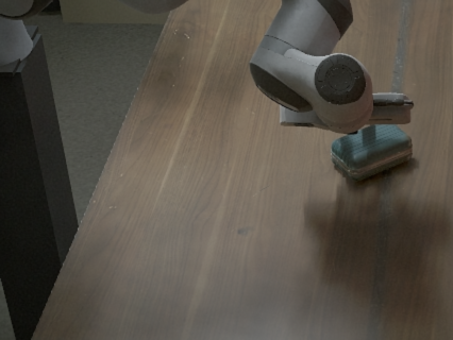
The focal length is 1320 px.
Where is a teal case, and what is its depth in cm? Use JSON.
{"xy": [364, 162], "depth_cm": 210.0}
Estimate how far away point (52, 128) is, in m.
2.664
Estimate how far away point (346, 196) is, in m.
2.096
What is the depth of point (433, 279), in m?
1.922
